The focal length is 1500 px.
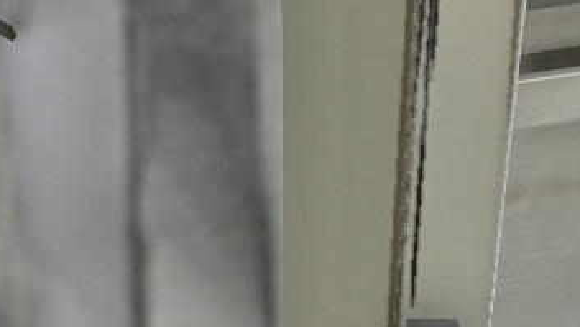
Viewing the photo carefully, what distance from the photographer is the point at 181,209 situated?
0.127 metres

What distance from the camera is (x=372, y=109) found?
146 mm

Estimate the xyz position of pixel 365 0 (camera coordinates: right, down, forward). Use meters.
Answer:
(0.007, -0.015, 0.141)

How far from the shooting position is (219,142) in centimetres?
12.5

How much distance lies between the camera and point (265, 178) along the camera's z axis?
12.8cm

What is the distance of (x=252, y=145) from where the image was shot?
0.126m

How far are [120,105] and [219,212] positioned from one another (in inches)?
0.55

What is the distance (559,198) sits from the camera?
39.7cm

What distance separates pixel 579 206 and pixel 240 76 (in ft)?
0.953

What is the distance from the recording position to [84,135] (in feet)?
0.420

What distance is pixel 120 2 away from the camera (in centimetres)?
11.6

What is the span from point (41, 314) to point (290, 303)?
0.034 meters

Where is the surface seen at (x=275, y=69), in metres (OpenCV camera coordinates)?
(-0.001, -0.008, 0.122)

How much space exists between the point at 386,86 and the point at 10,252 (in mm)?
41

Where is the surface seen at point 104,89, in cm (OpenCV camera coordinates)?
(-1.5, -0.6, 12.2)

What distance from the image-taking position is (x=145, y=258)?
13.0 centimetres
